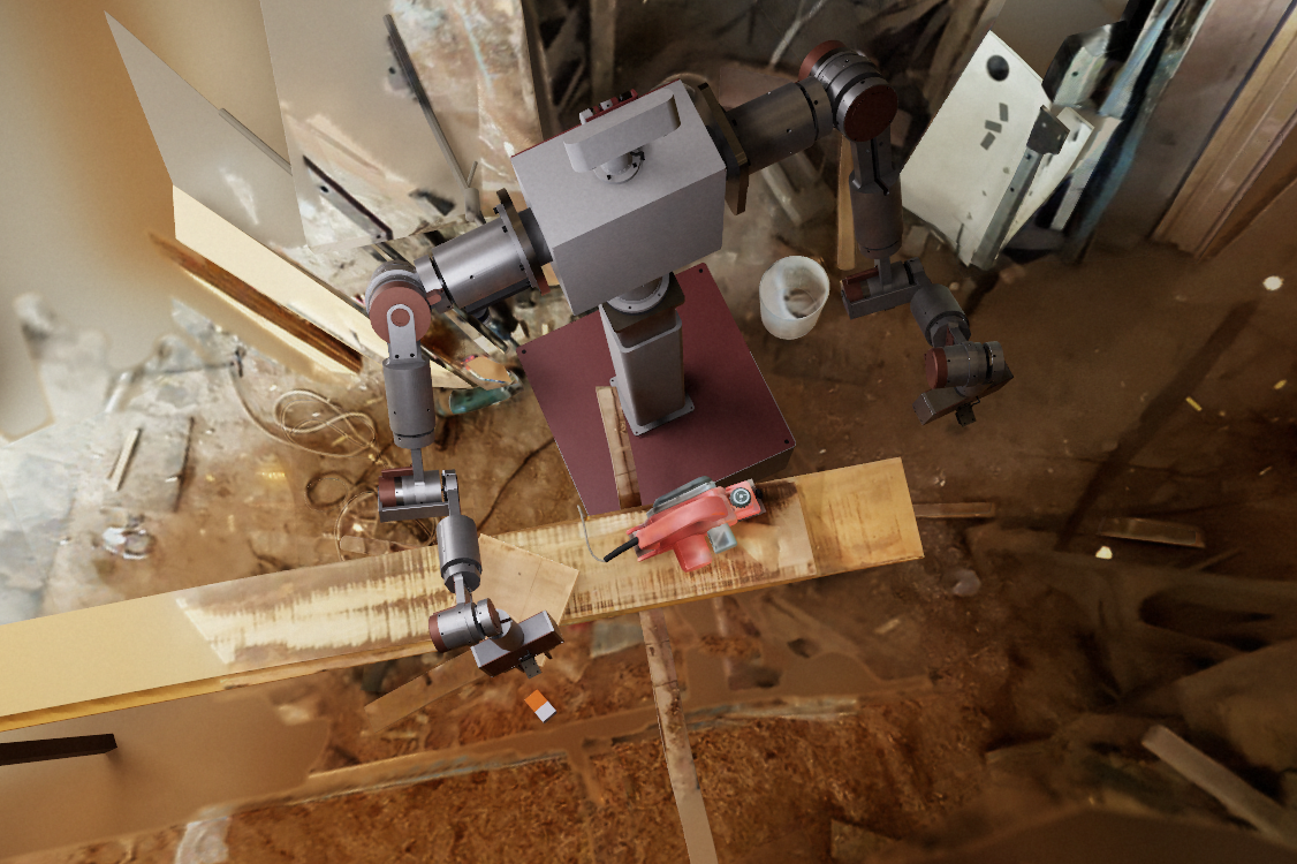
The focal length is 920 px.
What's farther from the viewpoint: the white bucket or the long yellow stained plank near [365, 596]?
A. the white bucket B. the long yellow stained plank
A. the white bucket
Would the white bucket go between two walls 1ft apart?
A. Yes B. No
A. Yes
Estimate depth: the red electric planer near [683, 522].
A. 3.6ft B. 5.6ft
B. 5.6ft
